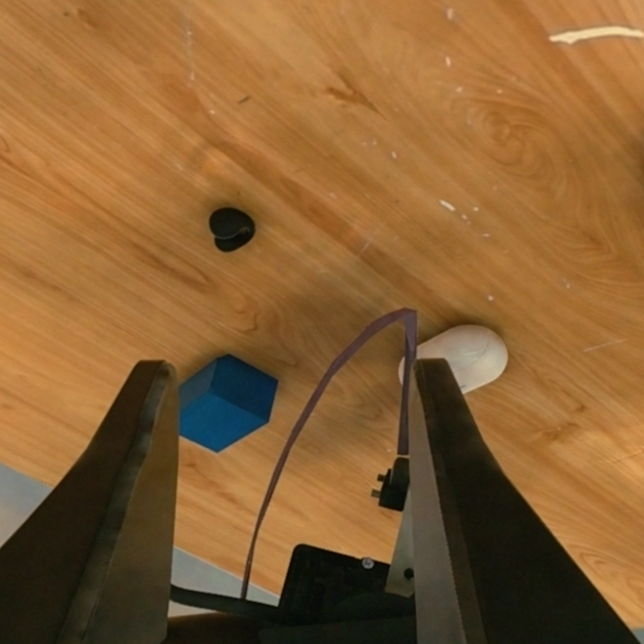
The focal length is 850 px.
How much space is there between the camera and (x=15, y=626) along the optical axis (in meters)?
0.106

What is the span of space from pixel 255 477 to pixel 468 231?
0.326 metres

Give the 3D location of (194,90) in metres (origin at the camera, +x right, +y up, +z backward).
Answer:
(-0.055, 0.101, -0.366)

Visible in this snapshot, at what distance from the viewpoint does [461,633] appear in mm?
109

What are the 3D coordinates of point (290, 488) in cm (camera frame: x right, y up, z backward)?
(-2.5, -13.0, -66.5)

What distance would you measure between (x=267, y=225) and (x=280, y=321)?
0.080 meters

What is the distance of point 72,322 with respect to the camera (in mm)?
528

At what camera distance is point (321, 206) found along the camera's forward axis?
411 millimetres

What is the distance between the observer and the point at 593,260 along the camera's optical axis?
1.345 feet

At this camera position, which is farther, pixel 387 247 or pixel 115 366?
pixel 115 366

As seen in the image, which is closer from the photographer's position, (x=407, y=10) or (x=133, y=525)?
(x=133, y=525)

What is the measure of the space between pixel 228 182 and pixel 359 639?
8.58 inches

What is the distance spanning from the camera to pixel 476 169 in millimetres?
376

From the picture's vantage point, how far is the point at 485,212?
0.396 metres

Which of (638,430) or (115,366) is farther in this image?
(115,366)

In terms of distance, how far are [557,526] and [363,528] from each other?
15.7cm

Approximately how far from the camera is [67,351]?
557mm
